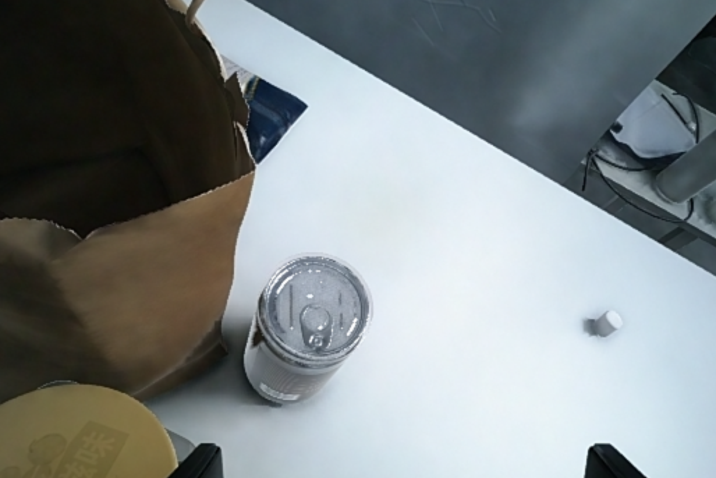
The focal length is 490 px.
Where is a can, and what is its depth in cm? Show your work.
Location: (315, 297)
Endpoints: (253, 316), (361, 343)
Span in the image = sqrt((361 - 253)**2 + (343 - 316)**2) = 111 px
Physical span ~ 6.7 cm
Distance = focal length * physical span / span in the image = 490 * 6.7 / 111 = 29.6 cm
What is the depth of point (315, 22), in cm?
98.9
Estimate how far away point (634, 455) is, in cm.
45.7
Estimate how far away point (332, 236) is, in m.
0.476
